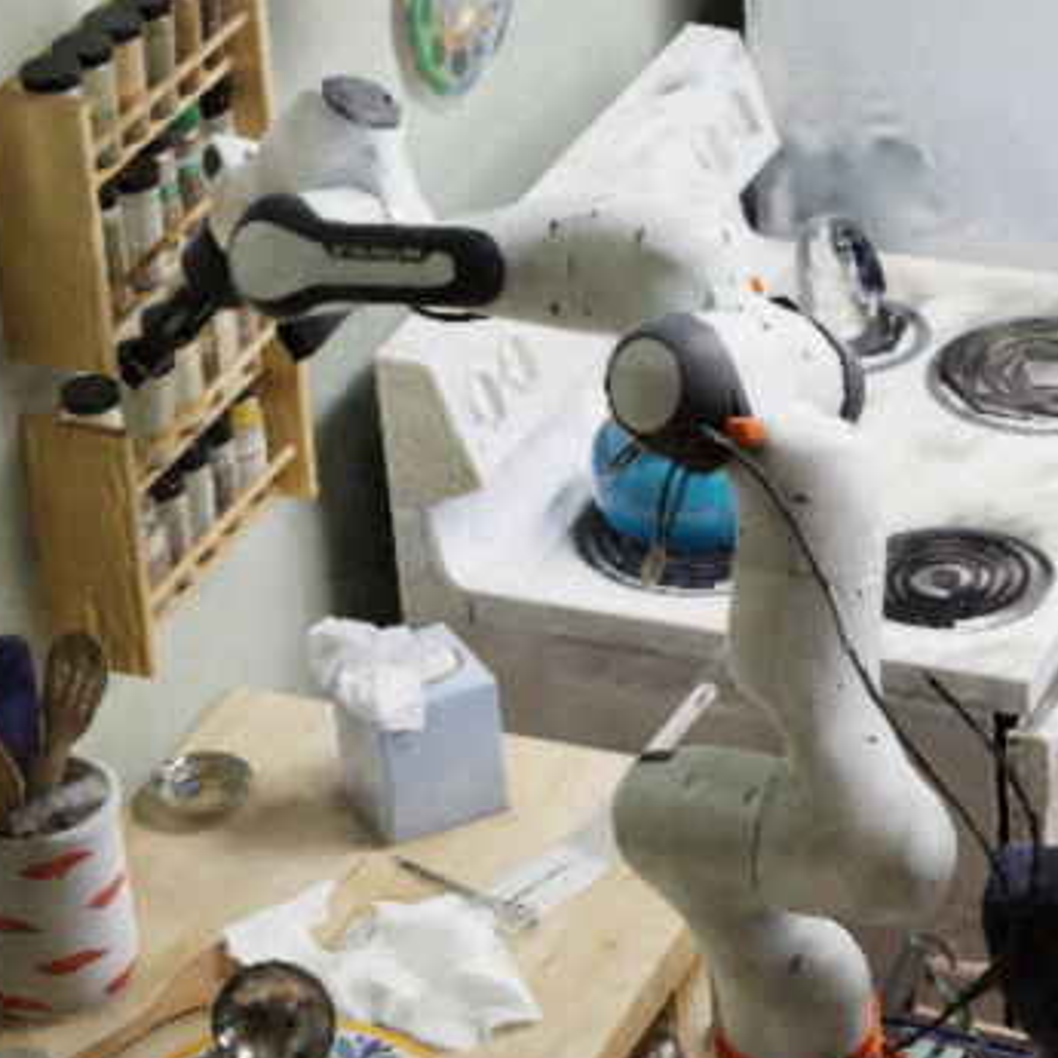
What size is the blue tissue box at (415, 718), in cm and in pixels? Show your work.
True size ≈ 18.1 cm
Opposite edges: (389, 629), (448, 830)
Size in pixels = √((448 − 389)² + (830 − 629)²) = 209 px
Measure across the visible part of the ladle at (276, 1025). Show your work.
True size ≈ 9.8 cm
Opposite edges: (217, 996), (329, 1051)
Size in pixels = √((329 − 217)² + (1051 − 996)²) = 125 px
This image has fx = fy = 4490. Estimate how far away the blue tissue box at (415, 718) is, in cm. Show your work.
Depth = focal length × true size ÷ size in pixels = 4490 × 18.1 ÷ 209 = 388.8 cm
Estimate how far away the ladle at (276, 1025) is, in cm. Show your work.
Depth = focal length × true size ÷ size in pixels = 4490 × 9.8 ÷ 125 = 352.0 cm
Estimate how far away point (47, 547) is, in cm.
372.3
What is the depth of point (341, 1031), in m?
3.574
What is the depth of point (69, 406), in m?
3.664
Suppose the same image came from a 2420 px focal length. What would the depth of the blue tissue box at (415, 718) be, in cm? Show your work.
Depth = focal length × true size ÷ size in pixels = 2420 × 18.1 ÷ 209 = 209.6 cm
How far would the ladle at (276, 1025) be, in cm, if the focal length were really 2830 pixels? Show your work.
Depth = focal length × true size ÷ size in pixels = 2830 × 9.8 ÷ 125 = 221.9 cm
